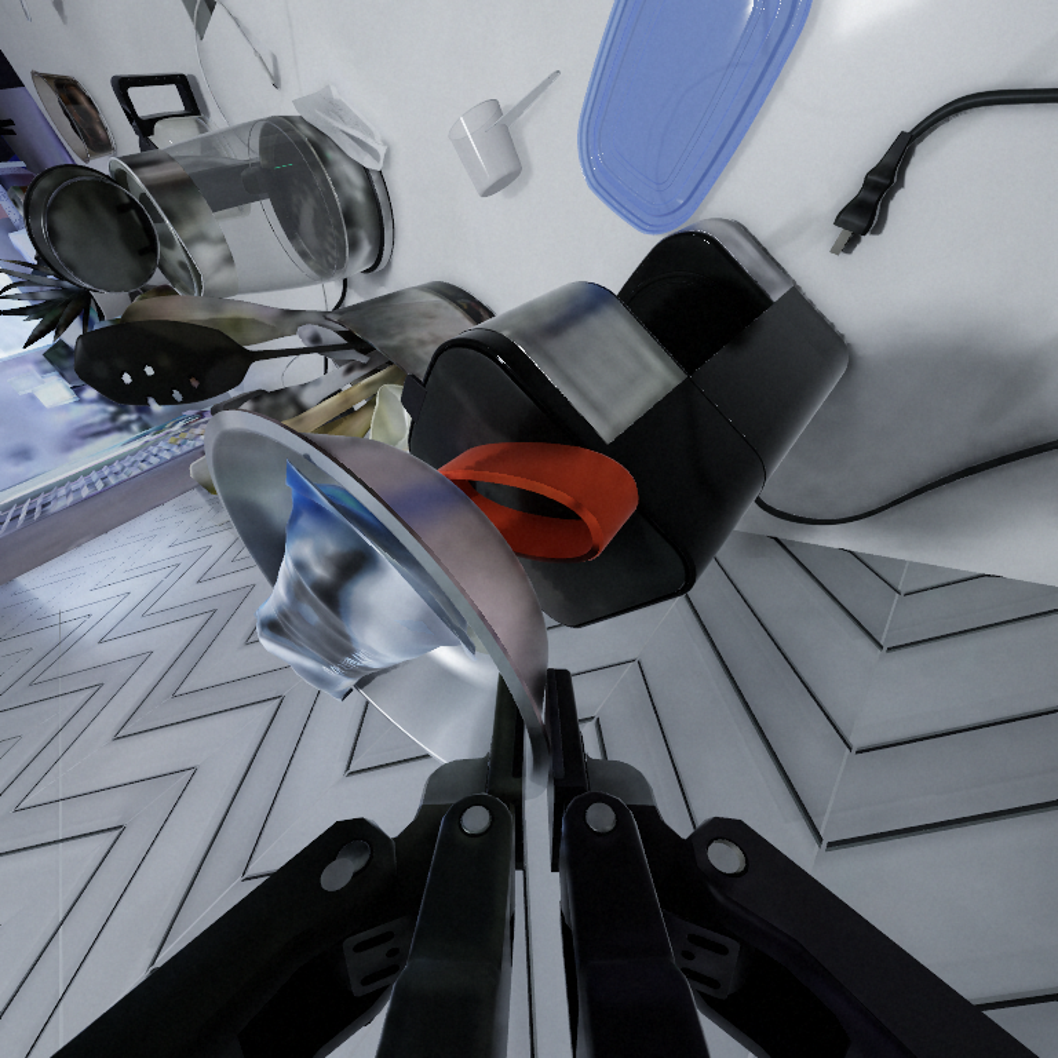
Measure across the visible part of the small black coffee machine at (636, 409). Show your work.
True size ≈ 14.3 cm
Opposite edges: (541, 295), (735, 526)
Apparent size = sqrt((735 - 541)^2 + (526 - 295)^2) = 302 px
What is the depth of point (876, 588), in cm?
36.0
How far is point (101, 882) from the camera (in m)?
0.349
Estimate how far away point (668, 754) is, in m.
0.301
